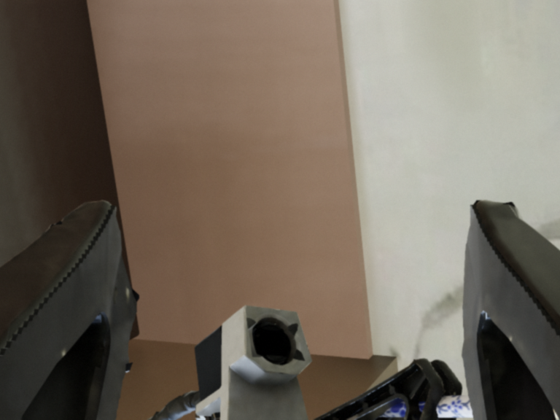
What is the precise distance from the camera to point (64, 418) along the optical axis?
0.096 metres

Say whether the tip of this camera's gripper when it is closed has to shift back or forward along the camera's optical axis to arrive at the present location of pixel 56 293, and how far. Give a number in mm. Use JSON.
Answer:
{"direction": "back", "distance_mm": 27}

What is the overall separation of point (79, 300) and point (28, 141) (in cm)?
77.0

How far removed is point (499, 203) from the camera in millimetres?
102

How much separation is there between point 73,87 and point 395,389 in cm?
64.8

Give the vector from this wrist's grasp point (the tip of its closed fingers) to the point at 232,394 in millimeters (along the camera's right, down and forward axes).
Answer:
(-22, 73, 253)

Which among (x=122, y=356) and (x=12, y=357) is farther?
(x=122, y=356)

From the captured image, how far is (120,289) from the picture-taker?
0.107 metres

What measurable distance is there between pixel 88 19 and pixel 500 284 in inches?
33.31

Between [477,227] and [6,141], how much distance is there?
2.486 feet

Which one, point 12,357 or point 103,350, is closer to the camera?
point 12,357

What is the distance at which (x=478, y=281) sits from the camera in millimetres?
99

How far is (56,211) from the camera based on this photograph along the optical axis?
854 mm

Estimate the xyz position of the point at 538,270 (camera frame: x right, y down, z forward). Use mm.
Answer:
(25, 6, 84)

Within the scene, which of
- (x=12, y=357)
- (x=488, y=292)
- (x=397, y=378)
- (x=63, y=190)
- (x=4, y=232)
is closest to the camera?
(x=12, y=357)

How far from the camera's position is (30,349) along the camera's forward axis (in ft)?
0.249

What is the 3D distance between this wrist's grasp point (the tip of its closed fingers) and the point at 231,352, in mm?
268

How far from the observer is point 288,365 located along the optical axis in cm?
37.0

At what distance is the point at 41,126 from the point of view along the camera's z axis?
0.835 metres

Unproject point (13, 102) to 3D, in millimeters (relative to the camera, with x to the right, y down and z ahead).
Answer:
(-246, -99, 808)

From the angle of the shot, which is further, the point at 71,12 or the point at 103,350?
the point at 71,12

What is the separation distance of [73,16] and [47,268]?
82.4 centimetres

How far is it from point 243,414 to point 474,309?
272 mm

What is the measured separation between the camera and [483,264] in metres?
0.096

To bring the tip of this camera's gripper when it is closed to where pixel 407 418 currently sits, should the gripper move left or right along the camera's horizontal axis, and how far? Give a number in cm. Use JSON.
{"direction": "right", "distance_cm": 4.1}

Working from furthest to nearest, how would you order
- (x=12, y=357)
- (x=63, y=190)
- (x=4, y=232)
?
(x=63, y=190)
(x=4, y=232)
(x=12, y=357)

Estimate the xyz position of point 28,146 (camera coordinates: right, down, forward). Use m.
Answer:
(-0.237, -0.060, 0.824)
